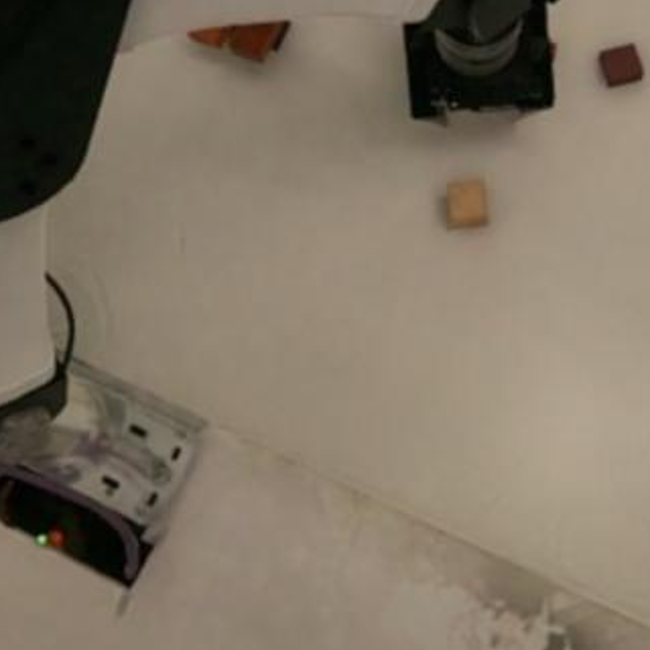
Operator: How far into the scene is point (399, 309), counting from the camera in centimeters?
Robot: 68.3
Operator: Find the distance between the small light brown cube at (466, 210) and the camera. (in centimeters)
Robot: 66.0
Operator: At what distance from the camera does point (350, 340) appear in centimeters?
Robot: 68.5
